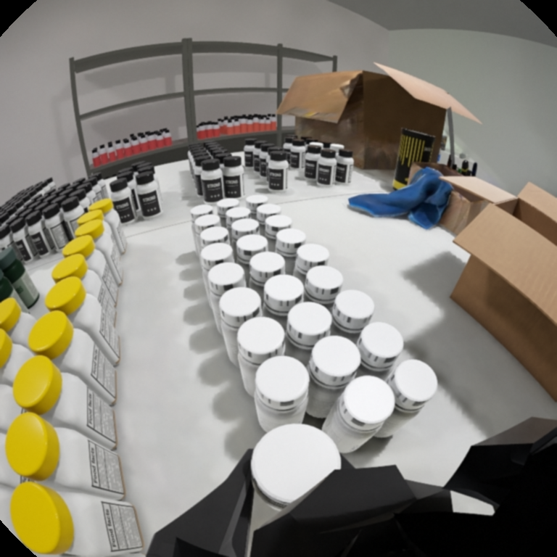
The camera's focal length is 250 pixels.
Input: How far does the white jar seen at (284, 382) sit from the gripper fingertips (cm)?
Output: 4.8 centimeters.
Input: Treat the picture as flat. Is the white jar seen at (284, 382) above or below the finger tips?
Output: Above.
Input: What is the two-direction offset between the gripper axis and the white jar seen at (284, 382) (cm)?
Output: 0.3 centimeters to the left, then 2.1 centimeters up.
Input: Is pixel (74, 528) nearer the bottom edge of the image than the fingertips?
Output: Yes.
